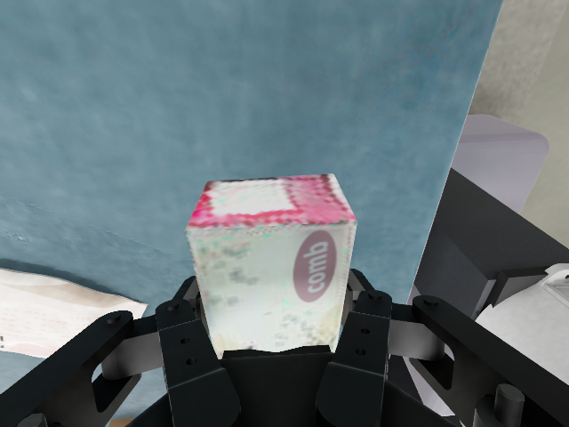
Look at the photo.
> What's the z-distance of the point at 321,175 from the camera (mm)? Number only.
132
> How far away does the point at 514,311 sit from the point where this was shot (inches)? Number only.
13.1
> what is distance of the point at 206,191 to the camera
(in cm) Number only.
12.3
